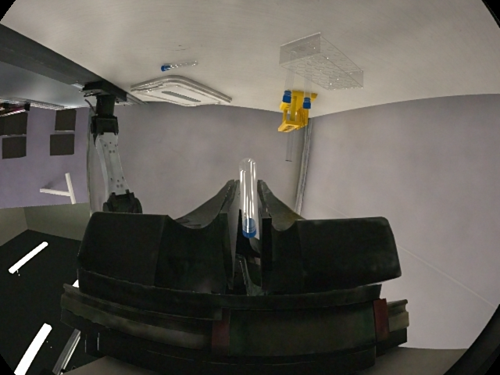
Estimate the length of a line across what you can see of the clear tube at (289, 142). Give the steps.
Actual span ≈ 9.5 cm
Edges: (288, 160), (291, 125)
Span in the image = √((291 - 288)² + (160 - 125)²) = 35 px
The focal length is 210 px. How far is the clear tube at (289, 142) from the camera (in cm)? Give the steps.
Distance from the camera = focal length × actual span / span in the image = 210 × 9.5 / 35 = 57.0 cm
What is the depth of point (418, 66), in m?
0.198
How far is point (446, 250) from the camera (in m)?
0.271
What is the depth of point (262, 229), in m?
0.072
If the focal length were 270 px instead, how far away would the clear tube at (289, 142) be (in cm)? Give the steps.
Distance from the camera = focal length × actual span / span in the image = 270 × 9.5 / 35 = 73.3 cm
